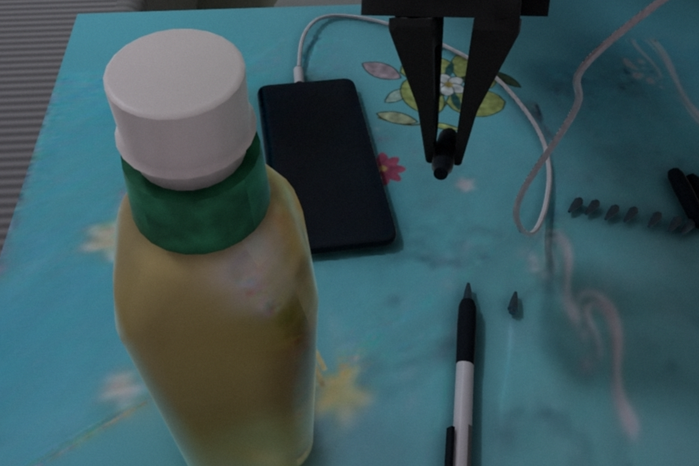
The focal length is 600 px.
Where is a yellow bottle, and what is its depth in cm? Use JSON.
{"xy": [222, 357], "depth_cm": 19.9}
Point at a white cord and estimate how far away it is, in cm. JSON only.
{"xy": [569, 119], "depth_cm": 32.1}
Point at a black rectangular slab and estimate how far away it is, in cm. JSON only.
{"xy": [294, 138], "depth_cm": 46.9}
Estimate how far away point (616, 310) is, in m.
0.386
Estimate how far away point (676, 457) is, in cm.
32.9
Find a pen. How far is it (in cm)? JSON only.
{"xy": [459, 445], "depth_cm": 32.2}
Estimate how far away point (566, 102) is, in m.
0.509
